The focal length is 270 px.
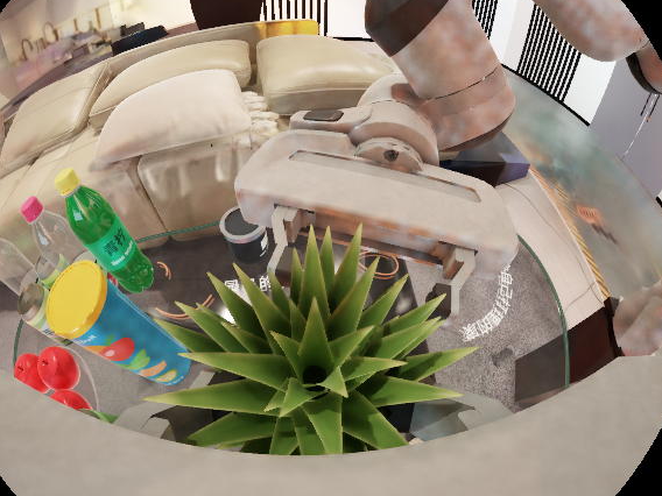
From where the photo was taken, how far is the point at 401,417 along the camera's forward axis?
69mm

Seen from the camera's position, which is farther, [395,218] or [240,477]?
[395,218]

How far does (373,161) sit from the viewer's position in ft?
0.621

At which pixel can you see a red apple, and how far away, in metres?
(53,358), 0.205 metres

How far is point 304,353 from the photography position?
0.063 m

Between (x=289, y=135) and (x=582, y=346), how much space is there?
2.428 ft

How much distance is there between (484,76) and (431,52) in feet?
0.162

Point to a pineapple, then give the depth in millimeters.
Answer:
[323,331], 56 millimeters

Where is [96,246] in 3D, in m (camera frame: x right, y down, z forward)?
(-0.295, -0.001, 0.249)

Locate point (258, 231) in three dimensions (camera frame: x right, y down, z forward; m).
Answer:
(-0.100, -0.023, 0.362)

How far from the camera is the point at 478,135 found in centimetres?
21.3

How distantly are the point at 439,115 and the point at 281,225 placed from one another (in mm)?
179

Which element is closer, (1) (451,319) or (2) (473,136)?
(1) (451,319)

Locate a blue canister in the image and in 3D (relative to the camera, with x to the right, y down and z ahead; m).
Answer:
(113, 317), at (-0.176, 0.058, 0.164)

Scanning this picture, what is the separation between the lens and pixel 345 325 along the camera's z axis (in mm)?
66

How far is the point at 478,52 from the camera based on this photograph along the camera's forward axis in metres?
0.157

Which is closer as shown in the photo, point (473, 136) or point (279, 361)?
point (279, 361)

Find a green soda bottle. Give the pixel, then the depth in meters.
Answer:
(96, 210), 0.232 meters

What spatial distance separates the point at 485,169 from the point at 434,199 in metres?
1.165

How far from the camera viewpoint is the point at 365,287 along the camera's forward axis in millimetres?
61

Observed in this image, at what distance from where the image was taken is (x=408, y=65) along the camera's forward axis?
0.191 m
